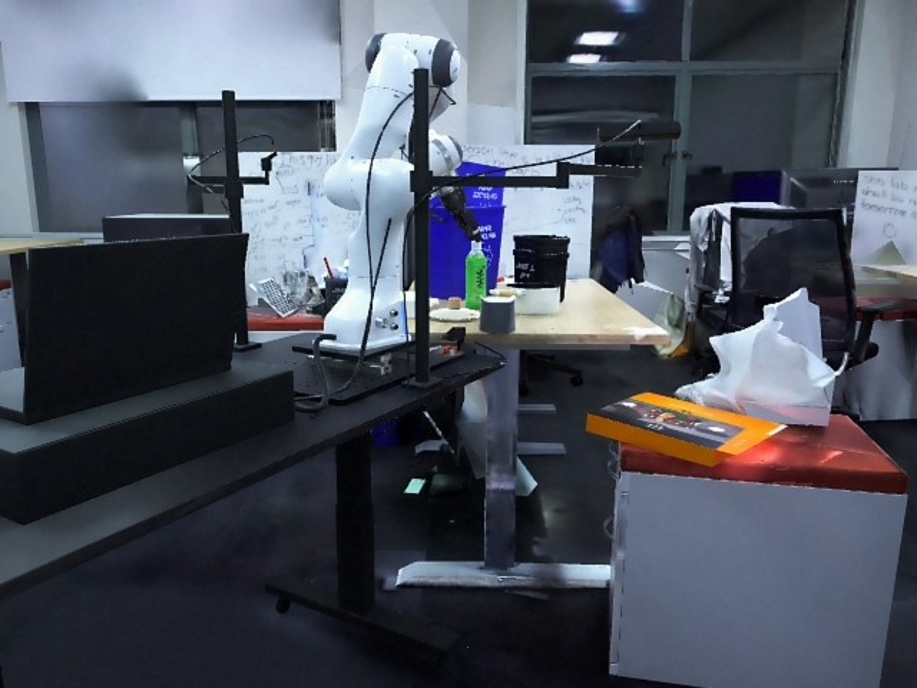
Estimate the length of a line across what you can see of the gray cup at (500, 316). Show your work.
Real size ≈ 9.0 cm
Edges: (480, 316), (515, 316)
Size in the image = 515 - 480 = 35 px
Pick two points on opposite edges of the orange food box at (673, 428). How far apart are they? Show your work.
Real size ≈ 35.0 cm
Edges: (597, 410), (752, 447)
Size in the image = sqrt((752 - 597)^2 + (447 - 410)^2) = 159 px
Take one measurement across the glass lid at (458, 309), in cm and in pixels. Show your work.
Real size ≈ 11.7 cm
Edges: (434, 309), (475, 309)
Size in the image = 475 - 434 = 41 px
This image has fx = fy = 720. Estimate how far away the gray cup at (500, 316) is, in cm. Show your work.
Depth = focal length * real size / size in the image = 720 * 9.0 / 35 = 185.1 cm
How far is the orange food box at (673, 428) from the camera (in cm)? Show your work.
Depth = focal length * real size / size in the image = 720 * 35.0 / 159 = 158.5 cm
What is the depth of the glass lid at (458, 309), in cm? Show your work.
Depth = focal length * real size / size in the image = 720 * 11.7 / 41 = 205.5 cm
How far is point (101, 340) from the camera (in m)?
0.959
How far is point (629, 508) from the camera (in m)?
1.563
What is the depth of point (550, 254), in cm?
223.5
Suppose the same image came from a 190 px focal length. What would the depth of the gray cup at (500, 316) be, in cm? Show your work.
Depth = focal length * real size / size in the image = 190 * 9.0 / 35 = 48.9 cm
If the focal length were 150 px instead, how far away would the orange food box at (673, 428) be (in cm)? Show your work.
Depth = focal length * real size / size in the image = 150 * 35.0 / 159 = 33.0 cm
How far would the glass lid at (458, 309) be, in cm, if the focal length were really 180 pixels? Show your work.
Depth = focal length * real size / size in the image = 180 * 11.7 / 41 = 51.4 cm
